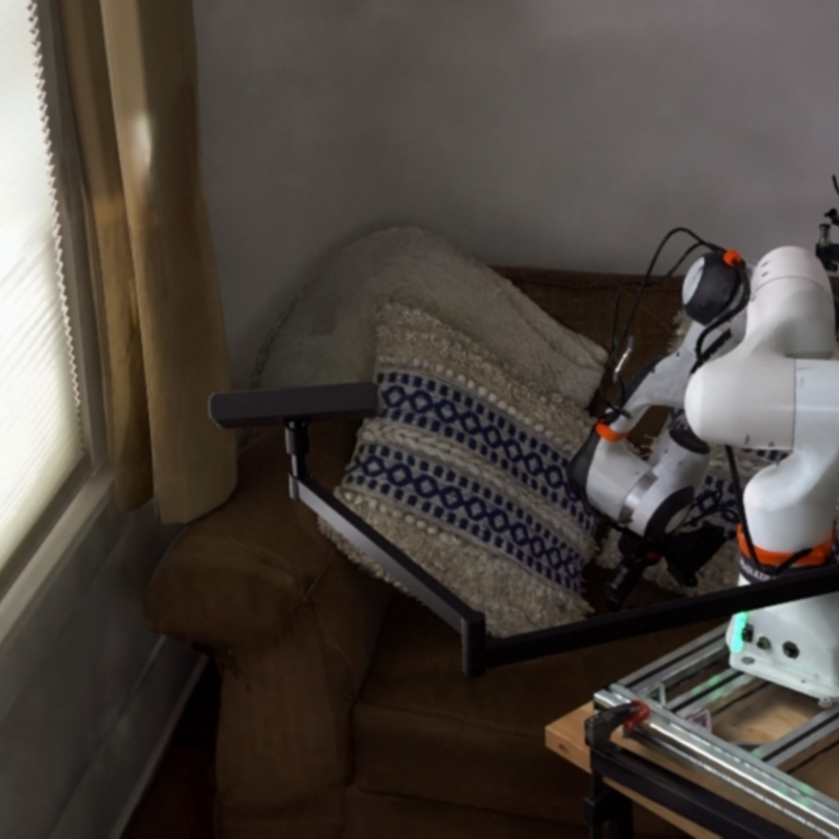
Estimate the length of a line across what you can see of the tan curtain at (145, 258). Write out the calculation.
True size ≈ 17.8 cm
Opposite edges: (93, 264), (213, 251)
Size in pixels = √((213 - 93)² + (264 - 251)²) = 121 px
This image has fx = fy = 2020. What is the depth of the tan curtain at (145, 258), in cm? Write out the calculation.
Depth = focal length · true size / size in pixels = 2020 · 17.8 / 121 = 297.2 cm
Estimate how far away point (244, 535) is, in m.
2.965
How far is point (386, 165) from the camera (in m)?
3.693
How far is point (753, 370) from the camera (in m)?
2.418
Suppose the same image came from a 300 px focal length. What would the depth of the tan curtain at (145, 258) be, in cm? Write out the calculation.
Depth = focal length · true size / size in pixels = 300 · 17.8 / 121 = 44.1 cm
